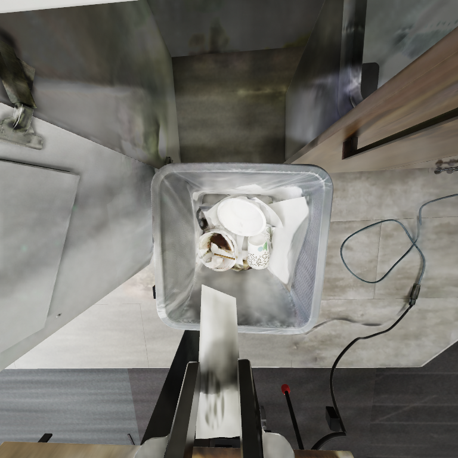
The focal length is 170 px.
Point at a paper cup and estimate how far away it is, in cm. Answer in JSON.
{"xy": [259, 259], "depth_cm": 56.3}
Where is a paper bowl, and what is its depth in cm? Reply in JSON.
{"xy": [249, 222], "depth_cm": 57.0}
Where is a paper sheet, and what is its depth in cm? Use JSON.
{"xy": [297, 215], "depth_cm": 43.9}
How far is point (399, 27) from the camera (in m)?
0.516
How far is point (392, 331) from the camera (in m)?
1.006
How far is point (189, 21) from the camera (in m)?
0.649
